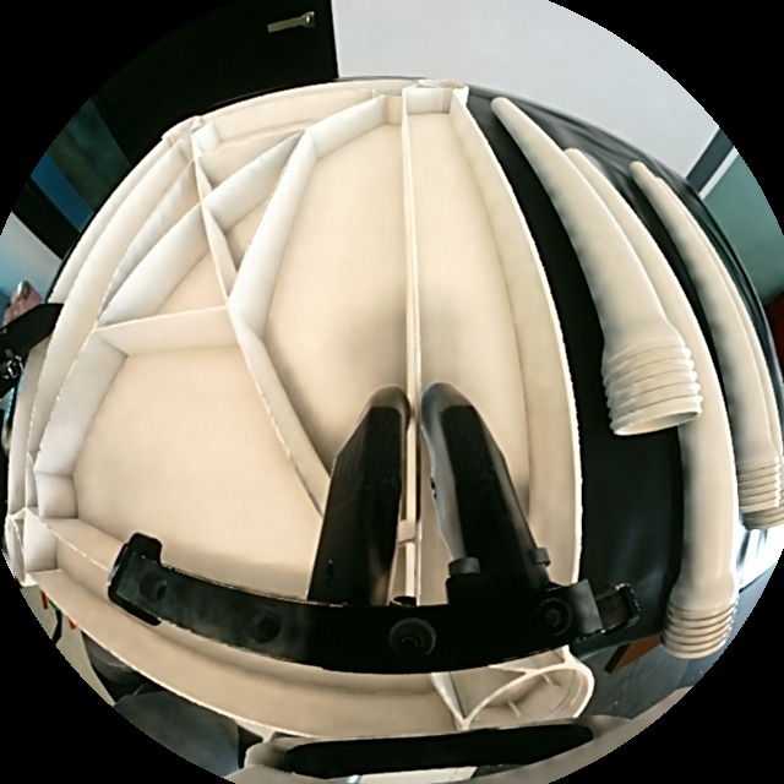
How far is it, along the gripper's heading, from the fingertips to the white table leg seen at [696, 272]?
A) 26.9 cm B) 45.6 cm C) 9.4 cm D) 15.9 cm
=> C
